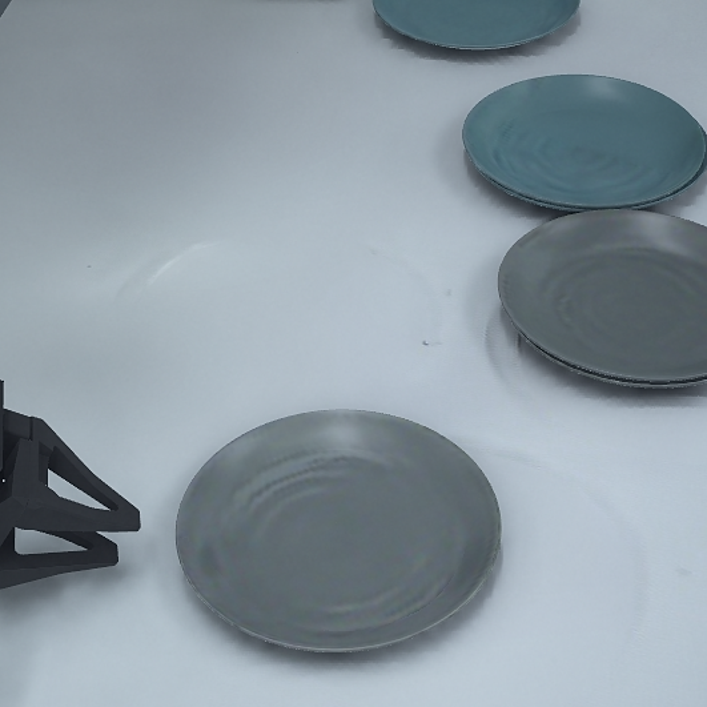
Prompt: Compute the depth of the teal plate located at <574, 124> in camera coordinates. Measure in millimetres.
Response: 1170

Prompt: Where along the depth axis is the grey plate located at <306, 523>, counting from the camera (millimetres)?
Response: 856

Prompt: Is the spot at <173, 398> farther from the camera than the spot at <57, 121>, or is it the other way around?
Response: spot at <57, 121>

Prompt: If I'm looking through this camera, how far away is the spot at <543, 567> (millimetres)?
Response: 832

Prompt: Judging from the image, how far is the spot at <302, 39> from the teal plate located at <574, 124> (millimetres)?
Response: 274

Prompt: Checking: how far is the spot at <425, 406> from my camera right now (millimetres)?
Response: 937

Prompt: How do the spot at <302, 39> and the spot at <619, 637> compare, which is closer to the camera?
Response: spot at <619, 637>

Prompt: How far does the camera sit from the spot at <609, 205> (millimetres)?
Response: 1057

